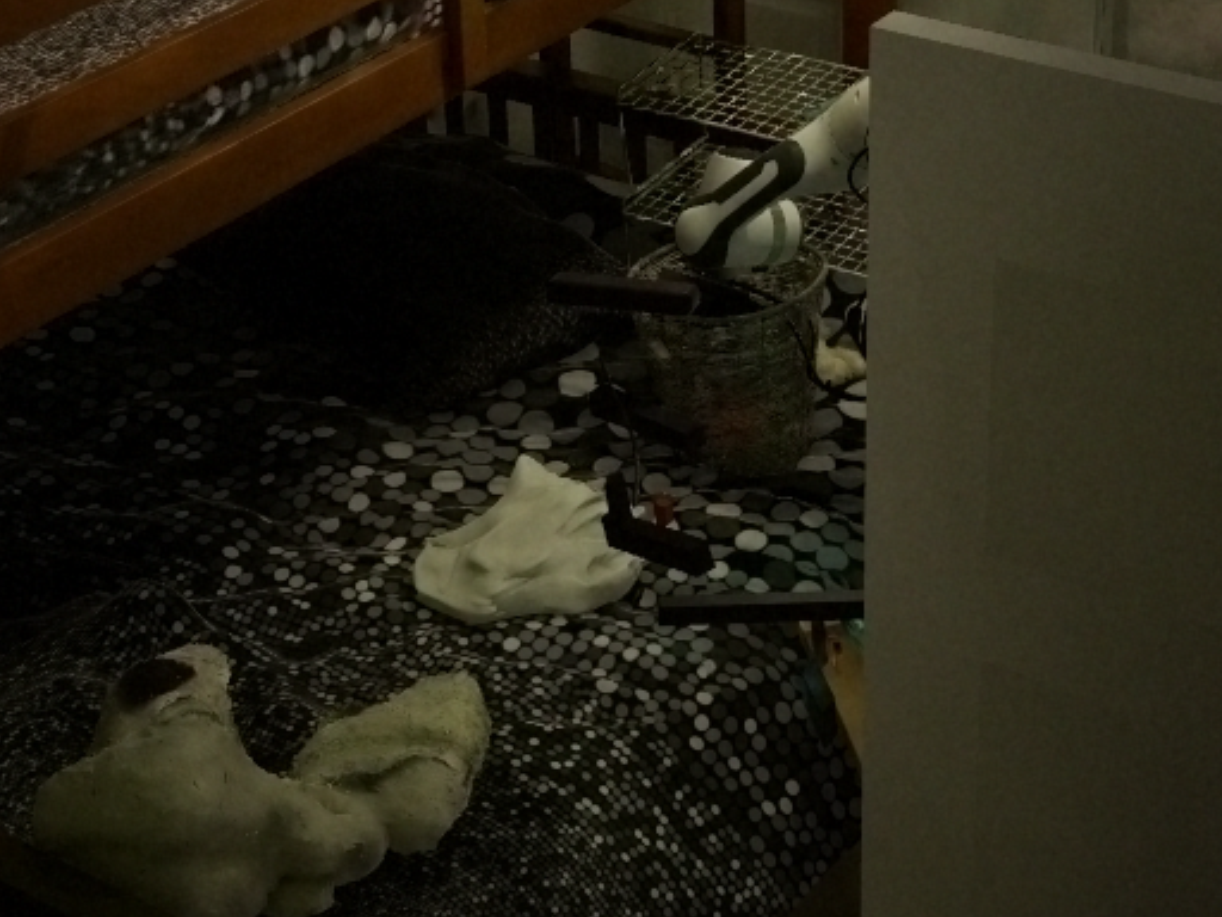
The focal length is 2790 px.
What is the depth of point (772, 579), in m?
3.670
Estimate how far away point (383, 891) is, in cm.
314.0
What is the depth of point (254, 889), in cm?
299.7
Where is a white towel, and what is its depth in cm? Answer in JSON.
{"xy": [478, 581], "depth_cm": 355.8}
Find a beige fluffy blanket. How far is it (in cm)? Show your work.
Position in the image: (113, 817)
Edges: (52, 774), (457, 817)
Apparent size = √((457 - 52)² + (817 - 774)²) = 407 px
Real size ≈ 44.6 cm
Distance from the camera = focal length · real size / apparent size = 2790 · 44.6 / 407 = 305.7 cm
